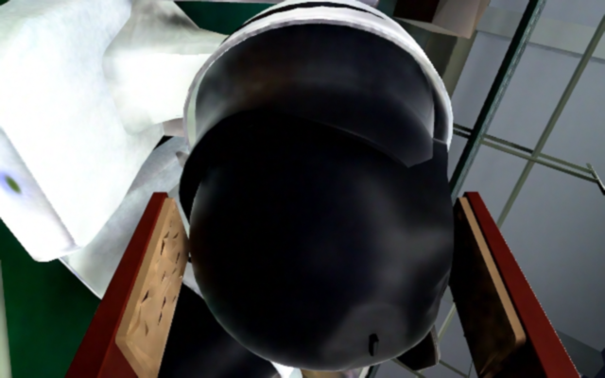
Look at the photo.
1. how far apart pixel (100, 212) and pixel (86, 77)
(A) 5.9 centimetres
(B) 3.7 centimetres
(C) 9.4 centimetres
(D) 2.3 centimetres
A
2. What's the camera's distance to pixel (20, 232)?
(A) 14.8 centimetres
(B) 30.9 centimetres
A
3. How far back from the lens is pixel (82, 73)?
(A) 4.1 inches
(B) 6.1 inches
B
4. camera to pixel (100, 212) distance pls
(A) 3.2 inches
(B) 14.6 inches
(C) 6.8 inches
C
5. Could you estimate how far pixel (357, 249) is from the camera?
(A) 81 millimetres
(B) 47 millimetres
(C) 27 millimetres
A
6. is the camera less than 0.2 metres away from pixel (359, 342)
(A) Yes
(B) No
A
